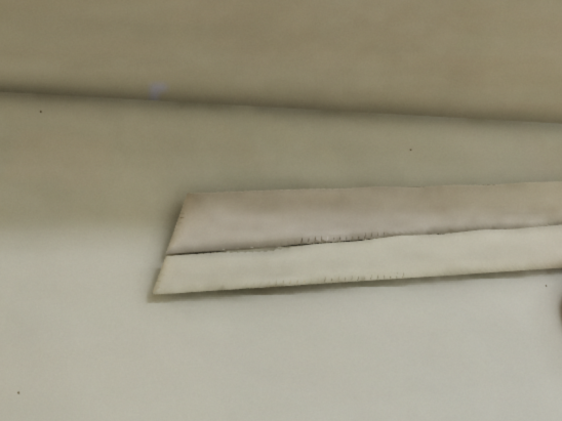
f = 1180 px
What is the true 3D distance from the long flat strip @ (256, 263) to the flat whitish strip @ (382, 219)?
Around 3.9 cm.
From the camera, how far is the flat whitish strip @ (382, 219)?
Roughly 27.2 cm from the viewpoint.
What's the straight distance from pixel (270, 130) over to pixel (290, 386)?
About 7.0 cm, straight-line.
distance pixel (379, 122) and pixel (398, 369)
About 7.5 cm, straight-line.
Tell me how far into the scene pixel (270, 130) sits, measured from the camera.
It's roughly 28.1 cm from the lens.
How much farther away does pixel (379, 122) sit than pixel (290, 386)?
Around 6.4 cm deeper.
So how much further back is pixel (446, 60) than pixel (37, 129), then?
4.4 cm, approximately.
